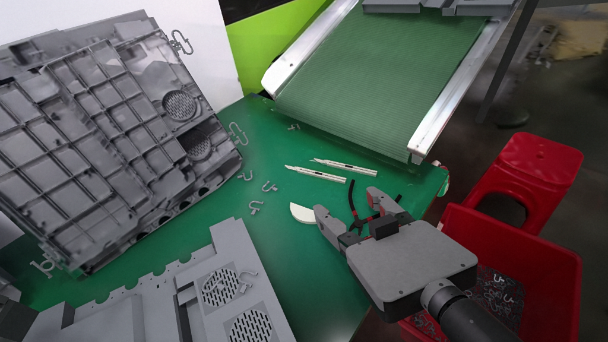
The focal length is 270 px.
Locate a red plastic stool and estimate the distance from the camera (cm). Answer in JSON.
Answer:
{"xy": [545, 165], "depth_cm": 104.0}

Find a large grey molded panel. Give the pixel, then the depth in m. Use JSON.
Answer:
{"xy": [113, 145], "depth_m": 0.517}

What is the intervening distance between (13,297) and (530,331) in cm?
151.8

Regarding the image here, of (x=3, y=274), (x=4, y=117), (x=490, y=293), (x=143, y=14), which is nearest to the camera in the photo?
(x=4, y=117)

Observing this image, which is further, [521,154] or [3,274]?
[521,154]

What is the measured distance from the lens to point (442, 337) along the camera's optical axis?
107.3 cm

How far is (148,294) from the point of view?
1.582 feet

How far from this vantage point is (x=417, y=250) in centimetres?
37.7

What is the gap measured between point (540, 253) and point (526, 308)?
0.774 feet

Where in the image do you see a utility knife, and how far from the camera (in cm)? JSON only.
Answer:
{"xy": [341, 179], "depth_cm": 66.9}

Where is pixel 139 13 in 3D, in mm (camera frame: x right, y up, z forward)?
(-397, 378, 645)

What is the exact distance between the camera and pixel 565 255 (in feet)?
3.338

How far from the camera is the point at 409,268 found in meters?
0.349

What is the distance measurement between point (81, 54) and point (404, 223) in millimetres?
636

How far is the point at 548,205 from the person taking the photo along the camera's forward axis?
102.0 cm

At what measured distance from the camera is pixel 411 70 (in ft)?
2.328

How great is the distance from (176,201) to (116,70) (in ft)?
0.963

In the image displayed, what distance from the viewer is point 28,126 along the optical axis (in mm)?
468

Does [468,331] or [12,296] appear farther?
[12,296]

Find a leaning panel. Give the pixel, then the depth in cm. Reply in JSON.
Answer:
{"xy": [131, 31], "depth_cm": 56.0}

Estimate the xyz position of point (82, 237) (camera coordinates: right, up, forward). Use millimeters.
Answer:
(-433, -130, 524)
